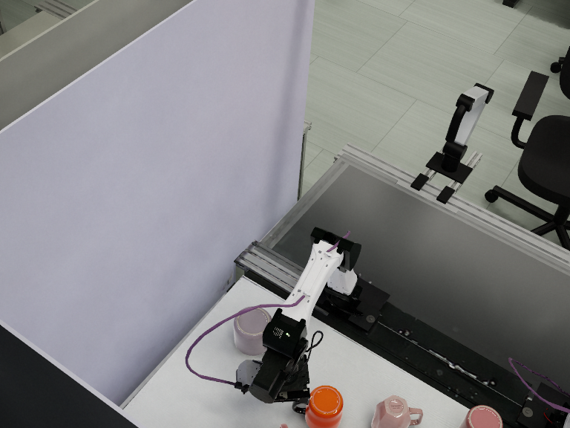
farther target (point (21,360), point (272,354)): point (272,354)
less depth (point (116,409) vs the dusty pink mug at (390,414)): point (116,409)
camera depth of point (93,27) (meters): 1.28
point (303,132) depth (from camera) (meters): 2.36
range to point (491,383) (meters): 1.77
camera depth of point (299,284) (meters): 1.43
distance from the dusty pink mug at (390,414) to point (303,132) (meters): 1.08
